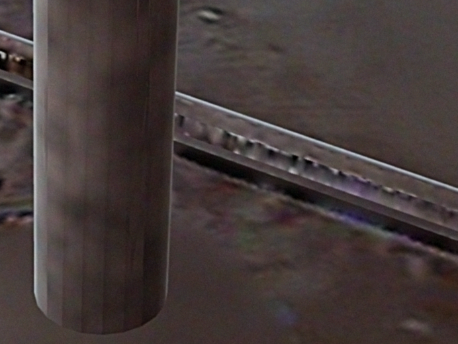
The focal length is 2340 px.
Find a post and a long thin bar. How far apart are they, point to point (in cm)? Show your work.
Post: at (85, 232), depth ~ 91.7 cm
Long thin bar: at (351, 175), depth ~ 100.7 cm
Offset across the image ~ 11.5 cm
Depth offset = 100.7 - 91.7 = 9.0 cm
Distance = sqrt(offset across the image**2 + depth offset**2) = sqrt(11.5**2 + 9.0**2) = 14.6 cm
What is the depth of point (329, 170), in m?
1.011
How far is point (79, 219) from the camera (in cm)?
91.4
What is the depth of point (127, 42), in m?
0.863
